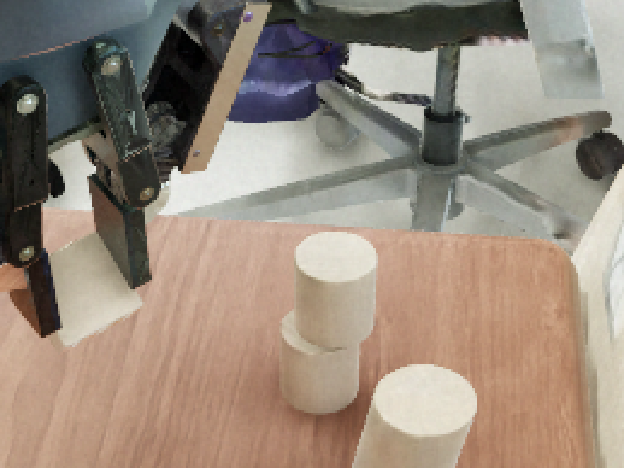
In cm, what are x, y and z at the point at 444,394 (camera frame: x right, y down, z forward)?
(4.0, 4.9, 40.5)

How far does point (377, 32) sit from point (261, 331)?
3.244 feet

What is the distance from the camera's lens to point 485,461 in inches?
18.29

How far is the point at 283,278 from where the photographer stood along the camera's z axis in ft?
1.794

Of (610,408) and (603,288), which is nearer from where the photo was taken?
(610,408)

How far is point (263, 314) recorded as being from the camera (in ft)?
1.734

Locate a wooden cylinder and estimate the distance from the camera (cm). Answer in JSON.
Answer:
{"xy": [401, 408], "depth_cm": 40.0}

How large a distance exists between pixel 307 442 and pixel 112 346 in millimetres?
91

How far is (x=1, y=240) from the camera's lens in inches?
15.21

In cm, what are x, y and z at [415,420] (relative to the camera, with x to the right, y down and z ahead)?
(3.1, 5.5, 39.6)

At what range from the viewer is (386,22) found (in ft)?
4.800

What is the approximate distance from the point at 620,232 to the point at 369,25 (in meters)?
0.950

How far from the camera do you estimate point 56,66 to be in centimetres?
35.7

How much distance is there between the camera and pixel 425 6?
4.279 feet

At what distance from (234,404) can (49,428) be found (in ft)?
0.218

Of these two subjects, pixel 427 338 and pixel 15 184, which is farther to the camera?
pixel 427 338

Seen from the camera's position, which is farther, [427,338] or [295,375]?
[427,338]

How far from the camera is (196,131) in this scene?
40.4 centimetres
